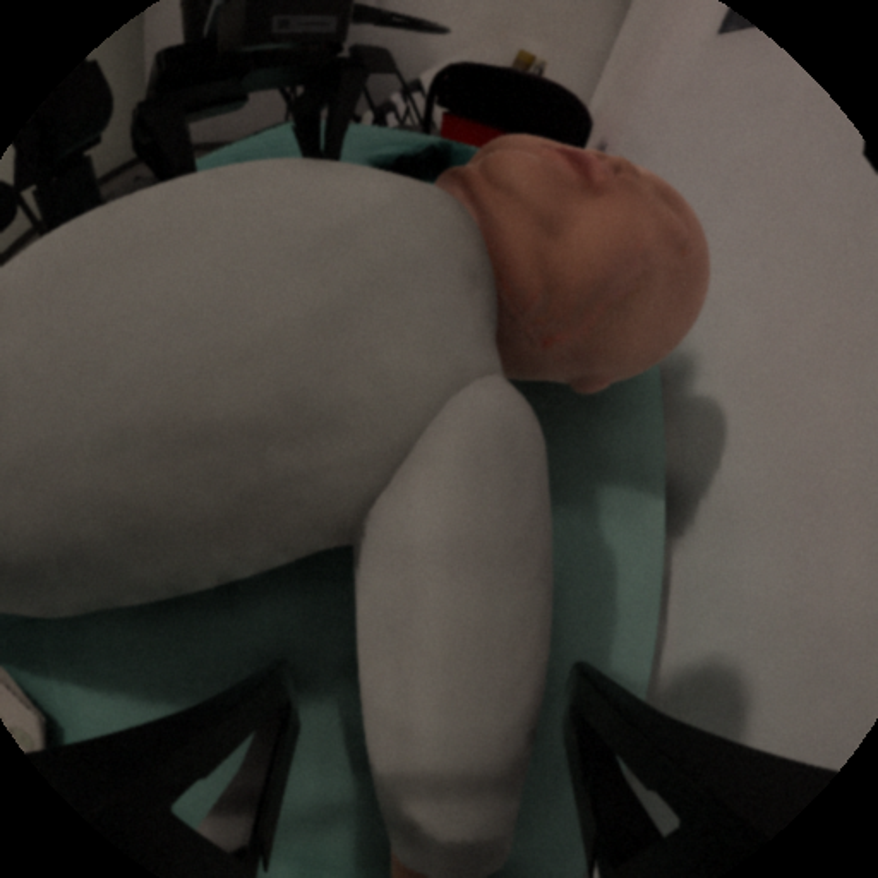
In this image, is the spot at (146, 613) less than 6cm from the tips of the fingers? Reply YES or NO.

NO.

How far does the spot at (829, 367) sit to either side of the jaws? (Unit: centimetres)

Right by 21.4cm.

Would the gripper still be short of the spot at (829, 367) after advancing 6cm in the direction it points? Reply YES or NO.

NO.

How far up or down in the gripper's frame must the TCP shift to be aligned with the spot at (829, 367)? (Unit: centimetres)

Up by 9.8cm.

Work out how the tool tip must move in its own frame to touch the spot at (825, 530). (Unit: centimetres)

Right by 18.5cm, then up by 2.0cm, then forward by 1.8cm.

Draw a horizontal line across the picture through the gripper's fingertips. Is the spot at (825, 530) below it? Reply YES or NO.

NO.

